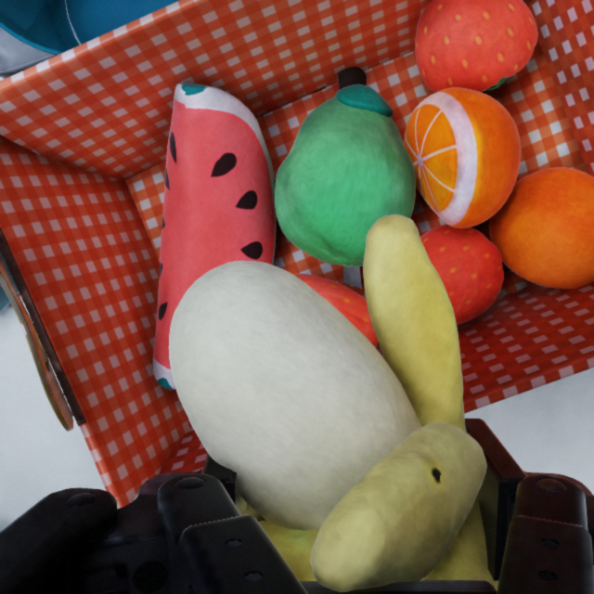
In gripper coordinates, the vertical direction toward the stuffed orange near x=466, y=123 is up.
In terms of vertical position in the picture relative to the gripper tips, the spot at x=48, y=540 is further down.
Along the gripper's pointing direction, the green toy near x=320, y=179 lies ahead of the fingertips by 4.6in.
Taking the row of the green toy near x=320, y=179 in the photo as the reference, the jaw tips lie below it.
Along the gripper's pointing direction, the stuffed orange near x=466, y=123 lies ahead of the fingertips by 4.3in.
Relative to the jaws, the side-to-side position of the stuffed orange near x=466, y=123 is 2.1in right.
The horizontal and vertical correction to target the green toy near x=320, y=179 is 0.2in left and 2.7in up.
